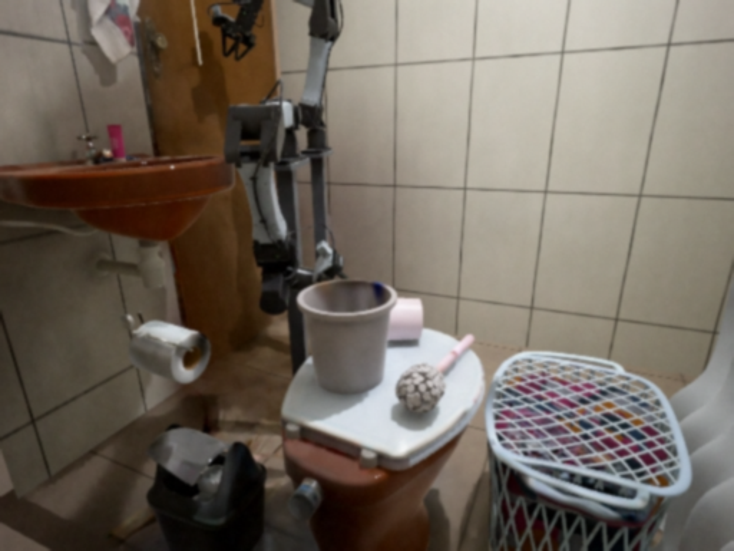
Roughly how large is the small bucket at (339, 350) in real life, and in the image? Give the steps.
Physical span ≈ 23.2 cm
Edge pixels: (346, 278), (346, 394)
Span in pixels = 394 - 278 = 116 px
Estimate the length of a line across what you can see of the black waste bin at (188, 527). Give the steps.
Physical span ≈ 23.3 cm
Edge pixels: (150, 487), (265, 487)
Span in pixels = 265 - 150 = 115 px
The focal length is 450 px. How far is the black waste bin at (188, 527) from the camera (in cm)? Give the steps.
Depth = focal length * physical span / span in pixels = 450 * 23.3 / 115 = 91.2 cm
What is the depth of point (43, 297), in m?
1.141
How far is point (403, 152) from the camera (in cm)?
181.8
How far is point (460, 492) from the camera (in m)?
1.134
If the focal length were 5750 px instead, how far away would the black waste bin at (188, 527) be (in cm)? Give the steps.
Depth = focal length * physical span / span in pixels = 5750 * 23.3 / 115 = 1165.0 cm
